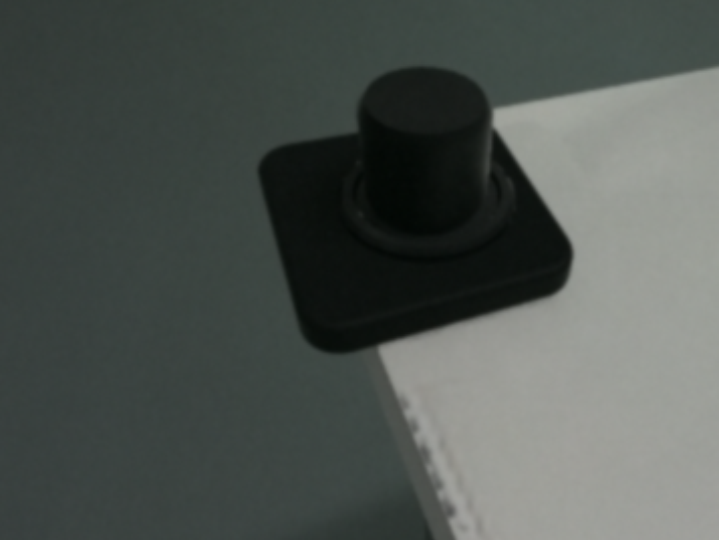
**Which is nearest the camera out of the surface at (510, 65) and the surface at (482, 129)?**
the surface at (482, 129)

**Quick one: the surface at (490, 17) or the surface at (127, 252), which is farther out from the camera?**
the surface at (490, 17)

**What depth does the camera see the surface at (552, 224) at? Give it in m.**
0.19 metres

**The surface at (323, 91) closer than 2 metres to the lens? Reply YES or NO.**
YES

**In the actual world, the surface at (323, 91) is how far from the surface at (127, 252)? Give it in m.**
0.56 metres

